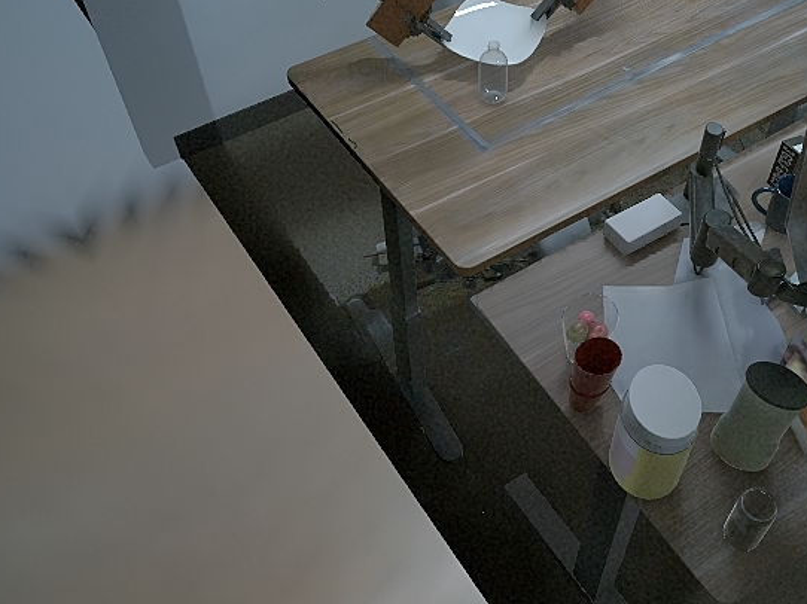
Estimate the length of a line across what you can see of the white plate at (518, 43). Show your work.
Real size ≈ 21.6 cm
Opposite edges: (451, 20), (538, 44)
Apparent size = sqrt((538 - 451)^2 + (44 - 20)^2) = 90 px
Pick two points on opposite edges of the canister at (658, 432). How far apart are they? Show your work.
Real size ≈ 11.3 cm
Opposite edges: (616, 422), (693, 442)
Apparent size = sqrt((693 - 616)^2 + (442 - 422)^2) = 80 px
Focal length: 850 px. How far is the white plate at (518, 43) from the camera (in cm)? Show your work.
Depth = focal length * real size / apparent size = 850 * 21.6 / 90 = 204.0 cm
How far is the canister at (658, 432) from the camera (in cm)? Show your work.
Depth = focal length * real size / apparent size = 850 * 11.3 / 80 = 120.1 cm
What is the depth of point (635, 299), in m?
1.590
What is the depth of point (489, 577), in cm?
208.9
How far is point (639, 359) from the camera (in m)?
1.506
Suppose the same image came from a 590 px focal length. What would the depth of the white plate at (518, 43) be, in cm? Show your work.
Depth = focal length * real size / apparent size = 590 * 21.6 / 90 = 141.6 cm
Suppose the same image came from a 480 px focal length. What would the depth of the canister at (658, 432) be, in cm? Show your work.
Depth = focal length * real size / apparent size = 480 * 11.3 / 80 = 67.8 cm
